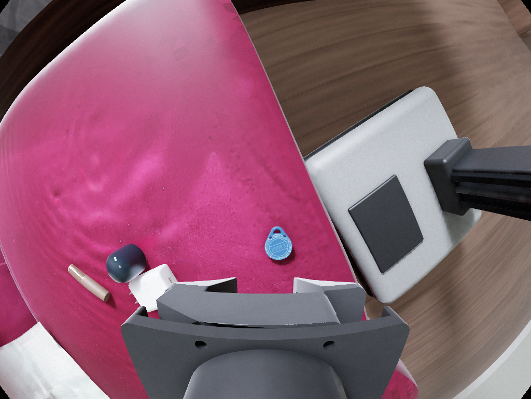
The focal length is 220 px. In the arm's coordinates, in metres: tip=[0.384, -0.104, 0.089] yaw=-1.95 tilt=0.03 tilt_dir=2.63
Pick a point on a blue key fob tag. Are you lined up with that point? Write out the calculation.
Blue key fob tag: pixel (276, 244)
Where the gripper would land: (265, 257)
Gap right in the picture ≈ 0.010 m
Gap up in the picture ≈ 0.016 m
Picture right, in the arm's axes = (cos(yaw), sin(yaw)) = (cos(-1.95), sin(-1.95)) = (-0.370, -0.929)
Picture up, in the arm's axes = (-sin(yaw), cos(yaw)) = (0.929, -0.370)
Move = gap right × picture right + gap up × picture up = 0.010 × (-0.370, -0.929) + 0.016 × (0.929, -0.370) = (0.011, -0.015) m
Goal = tip + move = (0.384, -0.104) + (0.011, -0.015) = (0.395, -0.119) m
Length of the move = √(0.011² + (-0.015)²) = 0.019 m
Lined up (within 0.02 m)? 0.019 < 0.02, so yes
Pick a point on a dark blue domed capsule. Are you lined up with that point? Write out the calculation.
Dark blue domed capsule: pixel (124, 268)
Where the gripper would land: (265, 257)
Gap right in the picture ≈ -0.141 m
Gap up in the picture ≈ -0.007 m
Picture right, in the arm's axes = (cos(yaw), sin(yaw)) = (cos(-1.95), sin(-1.95)) = (-0.370, -0.929)
Picture up, in the arm's axes = (-sin(yaw), cos(yaw)) = (0.929, -0.370)
Move = gap right × picture right + gap up × picture up = -0.141 × (-0.370, -0.929) + (-0.007) × (0.929, -0.370) = (0.046, 0.134) m
Goal = tip + move = (0.384, -0.104) + (0.046, 0.134) = (0.430, 0.030) m
Length of the move = √(0.046² + 0.134²) = 0.142 m
Lined up (within 0.02 m)? 0.142 ≥ 0.02, so no
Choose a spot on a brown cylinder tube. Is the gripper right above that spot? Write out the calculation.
Brown cylinder tube: pixel (82, 277)
Where the gripper would land: (265, 257)
Gap right in the picture ≈ -0.244 m
Gap up in the picture ≈ -0.044 m
Picture right, in the arm's axes = (cos(yaw), sin(yaw)) = (cos(-1.95), sin(-1.95)) = (-0.370, -0.929)
Picture up, in the arm's axes = (-sin(yaw), cos(yaw)) = (0.929, -0.370)
Move = gap right × picture right + gap up × picture up = -0.244 × (-0.370, -0.929) + (-0.044) × (0.929, -0.370) = (0.049, 0.243) m
Goal = tip + move = (0.384, -0.104) + (0.049, 0.243) = (0.433, 0.139) m
Length of the move = √(0.049² + 0.243²) = 0.248 m
Lined up (within 0.02 m)? 0.248 ≥ 0.02, so no
